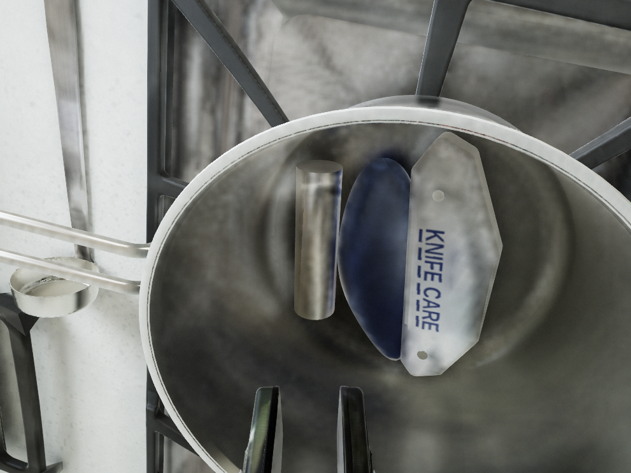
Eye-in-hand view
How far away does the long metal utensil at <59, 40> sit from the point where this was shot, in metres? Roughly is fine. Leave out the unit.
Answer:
0.29
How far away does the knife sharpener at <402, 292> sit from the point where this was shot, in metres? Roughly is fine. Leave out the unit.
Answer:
0.23
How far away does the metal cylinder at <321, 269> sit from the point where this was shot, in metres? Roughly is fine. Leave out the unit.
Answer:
0.24
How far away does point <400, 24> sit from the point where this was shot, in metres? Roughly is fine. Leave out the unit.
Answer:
0.27
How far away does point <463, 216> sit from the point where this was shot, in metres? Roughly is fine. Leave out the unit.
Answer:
0.20
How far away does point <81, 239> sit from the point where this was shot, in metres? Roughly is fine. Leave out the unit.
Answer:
0.16
